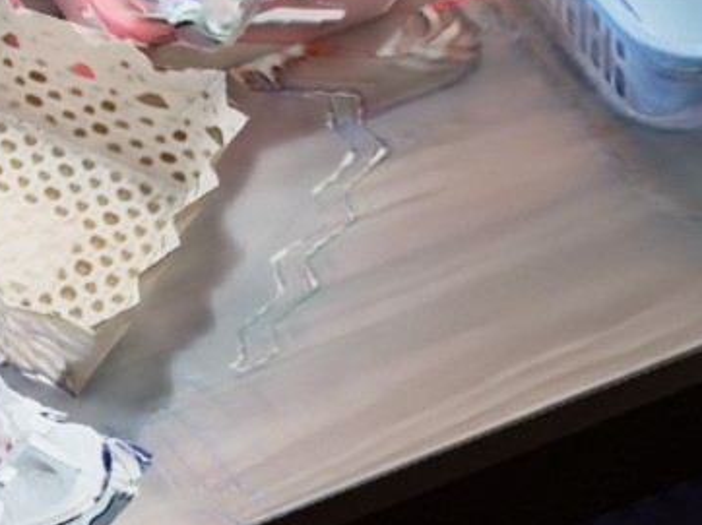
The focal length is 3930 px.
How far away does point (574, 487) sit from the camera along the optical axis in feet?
10.02

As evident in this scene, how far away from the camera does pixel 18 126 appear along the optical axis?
2.32 metres

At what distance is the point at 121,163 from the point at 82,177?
0.084 feet

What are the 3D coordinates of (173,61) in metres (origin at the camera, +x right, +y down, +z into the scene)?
(-0.105, -0.119, 2.325)

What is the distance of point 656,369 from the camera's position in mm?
2293

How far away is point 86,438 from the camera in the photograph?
1.95 metres

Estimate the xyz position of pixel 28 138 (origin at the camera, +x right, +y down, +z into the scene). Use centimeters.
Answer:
(-19.0, -7.3, 231.6)

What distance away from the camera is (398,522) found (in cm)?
294.1

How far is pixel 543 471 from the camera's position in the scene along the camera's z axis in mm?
3004

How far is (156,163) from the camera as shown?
2.31 m

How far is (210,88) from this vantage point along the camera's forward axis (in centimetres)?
226.7

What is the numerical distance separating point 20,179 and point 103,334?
17.7 centimetres

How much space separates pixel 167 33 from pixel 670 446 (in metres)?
0.94

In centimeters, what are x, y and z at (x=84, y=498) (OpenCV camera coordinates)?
(-13.1, 11.6, 192.9)

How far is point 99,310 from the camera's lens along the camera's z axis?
2.25 metres
